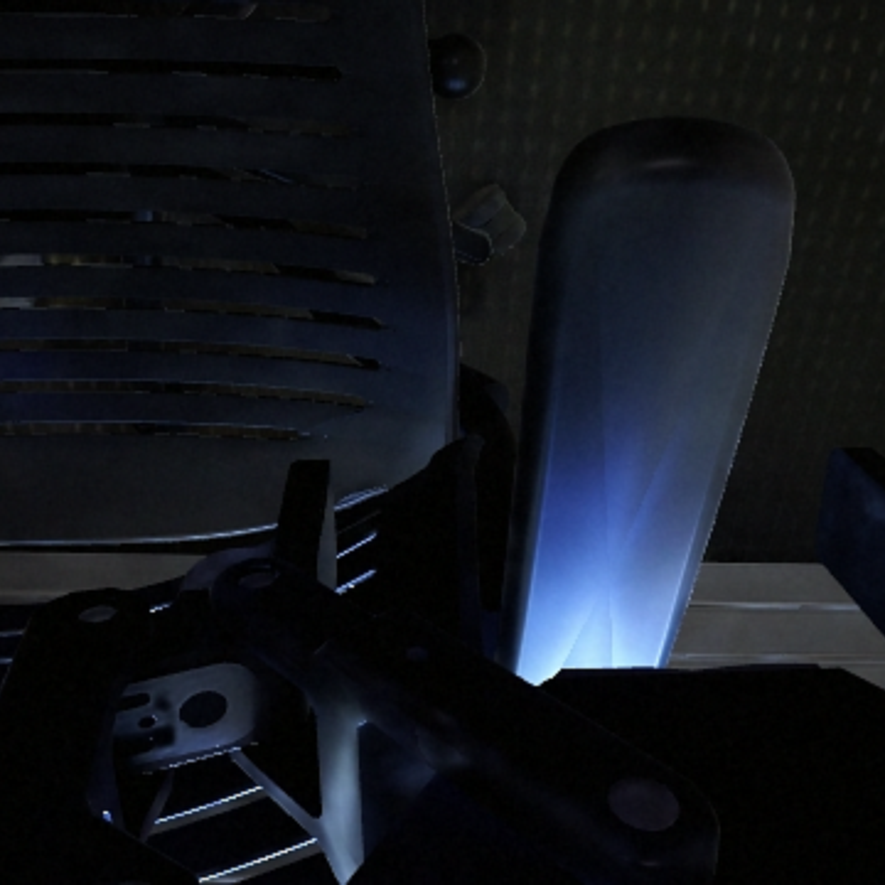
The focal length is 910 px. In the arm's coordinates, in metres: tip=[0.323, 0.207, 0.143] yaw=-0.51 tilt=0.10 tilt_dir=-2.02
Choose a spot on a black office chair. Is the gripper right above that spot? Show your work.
Black office chair: pixel (689, 320)
Spot straight below the gripper: (532, 374)
Gap right in the image ≈ 0.032 m
Gap up in the image ≈ 0.017 m
Image right, in the arm's axes = (cos(yaw), sin(yaw)) = (cos(-0.51), sin(-0.51)) = (0.873, -0.488)
Image up, in the arm's axes = (-sin(yaw), cos(yaw)) = (0.488, 0.873)
Move = gap right × image right + gap up × image up = 0.032 × (0.873, -0.488) + 0.017 × (0.488, 0.873) = (0.036, -0.001) m
Target = tip + move = (0.323, 0.207) + (0.036, -0.001) = (0.359, 0.206) m
Distance to move = √(0.036² + (-0.001)²) = 0.036 m
Lined up (within 0.02 m)? 0.036 ≥ 0.02, so no
